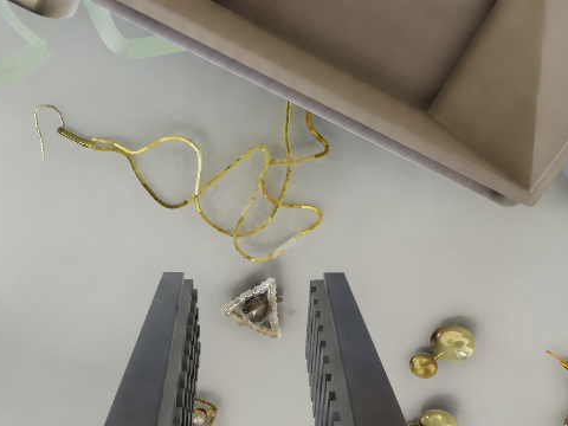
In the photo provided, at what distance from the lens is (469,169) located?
9.3 cm

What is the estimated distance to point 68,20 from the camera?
14.3cm

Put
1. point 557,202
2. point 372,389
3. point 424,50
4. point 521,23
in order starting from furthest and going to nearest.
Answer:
point 557,202 → point 424,50 → point 521,23 → point 372,389

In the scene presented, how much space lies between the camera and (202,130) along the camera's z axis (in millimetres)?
157

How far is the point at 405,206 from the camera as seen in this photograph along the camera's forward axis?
17.1 centimetres

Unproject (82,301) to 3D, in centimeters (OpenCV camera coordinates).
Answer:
(-7.0, 3.1, 17.9)

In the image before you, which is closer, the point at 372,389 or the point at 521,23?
the point at 372,389

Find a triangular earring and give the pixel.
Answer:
(260, 309)

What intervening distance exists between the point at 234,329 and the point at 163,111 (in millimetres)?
81

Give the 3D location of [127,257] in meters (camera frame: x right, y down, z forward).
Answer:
(-0.053, 0.015, 0.173)

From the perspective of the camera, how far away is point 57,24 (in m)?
0.14

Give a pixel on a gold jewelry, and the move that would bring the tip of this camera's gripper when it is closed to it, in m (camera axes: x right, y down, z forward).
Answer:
[308,116], offset (0.014, -0.053, 0.033)

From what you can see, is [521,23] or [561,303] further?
[561,303]

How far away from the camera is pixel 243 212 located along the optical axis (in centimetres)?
16.4

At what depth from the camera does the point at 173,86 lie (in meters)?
0.15

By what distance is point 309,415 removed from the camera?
20.5 centimetres

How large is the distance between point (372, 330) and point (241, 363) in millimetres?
49

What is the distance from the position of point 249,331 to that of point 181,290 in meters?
0.08

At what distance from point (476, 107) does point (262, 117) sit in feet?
0.20
